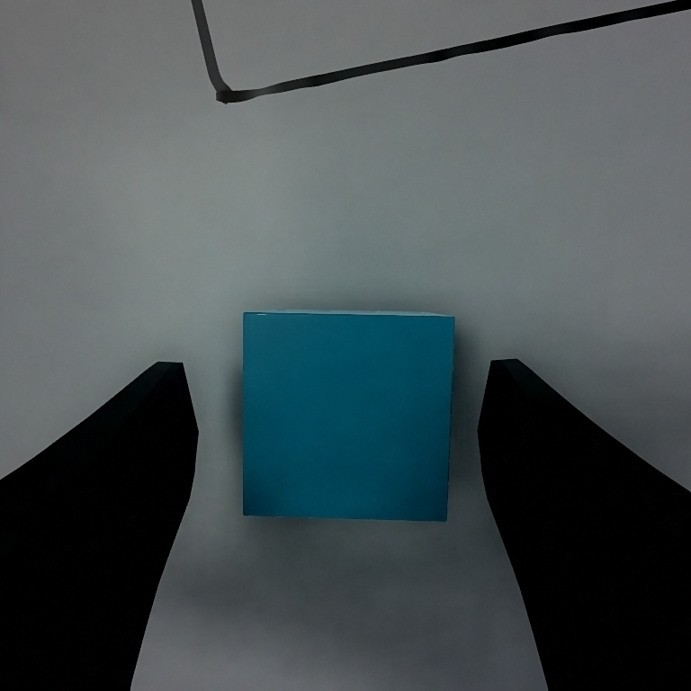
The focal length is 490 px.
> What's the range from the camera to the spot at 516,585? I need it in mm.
138 mm
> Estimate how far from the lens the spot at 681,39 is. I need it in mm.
124 mm
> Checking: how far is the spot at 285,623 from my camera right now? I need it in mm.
141 mm
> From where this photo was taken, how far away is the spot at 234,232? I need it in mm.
131 mm
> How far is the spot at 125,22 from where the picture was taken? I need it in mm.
127 mm
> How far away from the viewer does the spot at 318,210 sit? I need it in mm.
130 mm
